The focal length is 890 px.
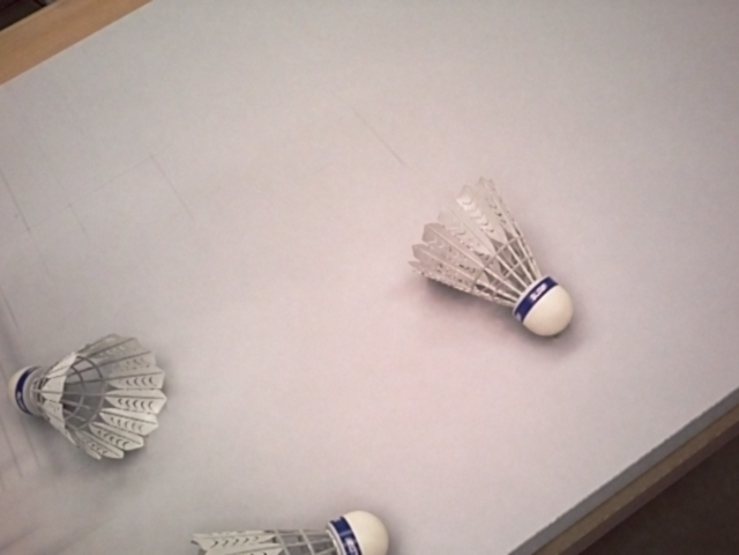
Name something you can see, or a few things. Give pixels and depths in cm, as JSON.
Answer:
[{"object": "white shuttlecock", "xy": [547, 309], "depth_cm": 41.8}]

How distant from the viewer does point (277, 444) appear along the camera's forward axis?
436 mm

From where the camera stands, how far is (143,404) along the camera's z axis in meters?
0.465

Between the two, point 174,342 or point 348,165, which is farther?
point 348,165

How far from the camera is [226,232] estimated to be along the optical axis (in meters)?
0.523

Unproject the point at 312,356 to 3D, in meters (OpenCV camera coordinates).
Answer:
(-0.030, 0.041, 0.461)

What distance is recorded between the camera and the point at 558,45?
0.551 m

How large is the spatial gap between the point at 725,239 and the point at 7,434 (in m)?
0.387

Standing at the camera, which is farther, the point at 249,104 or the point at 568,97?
the point at 249,104

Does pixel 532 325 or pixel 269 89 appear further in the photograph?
pixel 269 89

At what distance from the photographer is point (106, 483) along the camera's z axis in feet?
1.460

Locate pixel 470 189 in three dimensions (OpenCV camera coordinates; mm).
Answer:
(49, -43, 427)

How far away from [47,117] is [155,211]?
139mm

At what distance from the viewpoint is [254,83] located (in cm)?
59.5

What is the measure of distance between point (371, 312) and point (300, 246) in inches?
2.56

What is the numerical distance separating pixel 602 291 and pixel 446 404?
0.098m

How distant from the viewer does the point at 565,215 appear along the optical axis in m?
0.476

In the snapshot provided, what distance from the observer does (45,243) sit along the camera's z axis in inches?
21.74
